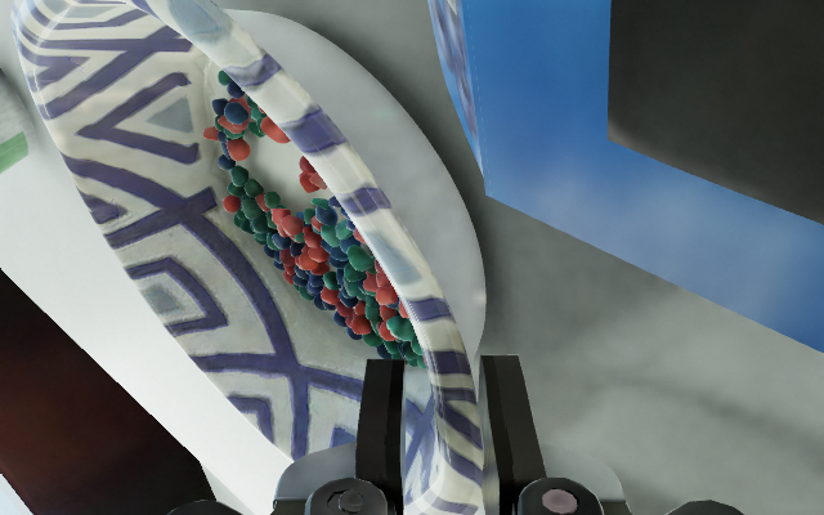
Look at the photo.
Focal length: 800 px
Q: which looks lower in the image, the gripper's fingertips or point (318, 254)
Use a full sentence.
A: The gripper's fingertips are lower in the image.
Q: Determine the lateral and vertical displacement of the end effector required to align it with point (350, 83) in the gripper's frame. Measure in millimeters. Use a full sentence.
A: Move the gripper 18 millimeters to the left and 58 millimeters up.
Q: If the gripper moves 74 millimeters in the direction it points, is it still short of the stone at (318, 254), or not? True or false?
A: false
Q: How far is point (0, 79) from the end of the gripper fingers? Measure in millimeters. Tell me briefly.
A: Measured from the fingertips, point (0, 79) is 266 millimeters away.
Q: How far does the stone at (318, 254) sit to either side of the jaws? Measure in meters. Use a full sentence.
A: Taken left-right from the claw, the stone at (318, 254) is located 0.030 meters to the left.
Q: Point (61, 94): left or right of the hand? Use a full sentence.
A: Aligning the TCP with point (61, 94) requires a shift to the left.
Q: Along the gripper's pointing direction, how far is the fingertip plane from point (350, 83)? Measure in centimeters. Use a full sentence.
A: For the fingertips to be even with point (350, 83), the arm must advance 1.7 centimeters.
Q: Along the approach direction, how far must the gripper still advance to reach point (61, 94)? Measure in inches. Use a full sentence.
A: Moving straight along its axis, the tool tip reaches the level of point (61, 94) after 2.5 inches.
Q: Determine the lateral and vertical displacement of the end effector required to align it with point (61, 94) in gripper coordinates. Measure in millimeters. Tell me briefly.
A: Go 92 millimeters to the left and 44 millimeters up.
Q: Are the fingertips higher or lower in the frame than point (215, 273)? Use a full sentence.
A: In the frame, the fingertips appear lower than point (215, 273).
